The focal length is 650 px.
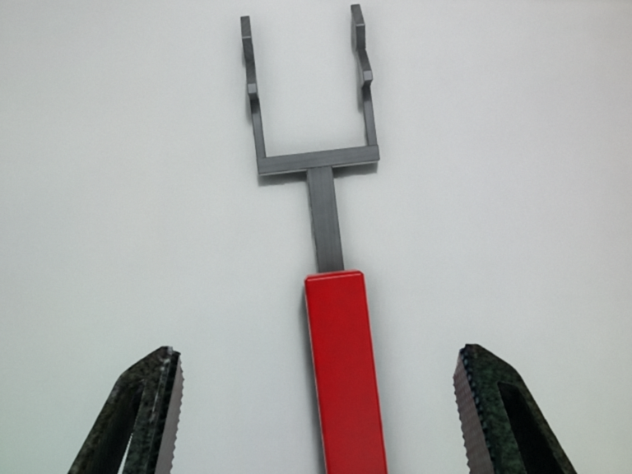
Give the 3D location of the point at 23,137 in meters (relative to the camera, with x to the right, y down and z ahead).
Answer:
(-0.091, -0.031, 0.204)

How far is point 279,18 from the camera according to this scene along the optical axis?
20.7cm

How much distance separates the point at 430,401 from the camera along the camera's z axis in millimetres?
206

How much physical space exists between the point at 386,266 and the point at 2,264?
120 millimetres

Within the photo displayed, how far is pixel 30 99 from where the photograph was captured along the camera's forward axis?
20.4cm

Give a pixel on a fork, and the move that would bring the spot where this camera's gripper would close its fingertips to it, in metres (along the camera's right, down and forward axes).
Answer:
(334, 327), offset (0.004, 0.003, 0.065)

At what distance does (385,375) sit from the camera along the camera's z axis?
0.673ft

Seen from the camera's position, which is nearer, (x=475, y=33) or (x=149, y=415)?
(x=149, y=415)

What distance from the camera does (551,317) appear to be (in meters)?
0.207

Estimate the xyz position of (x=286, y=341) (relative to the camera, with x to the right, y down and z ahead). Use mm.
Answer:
(-9, 33, 205)

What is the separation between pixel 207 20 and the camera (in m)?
0.206

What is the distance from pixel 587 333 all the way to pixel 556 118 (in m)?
0.070

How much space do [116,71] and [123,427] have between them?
129mm

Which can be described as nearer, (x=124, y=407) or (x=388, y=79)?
(x=124, y=407)

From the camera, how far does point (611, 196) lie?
0.208 meters

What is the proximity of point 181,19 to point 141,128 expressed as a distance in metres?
0.037

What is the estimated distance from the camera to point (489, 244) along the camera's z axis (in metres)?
0.207
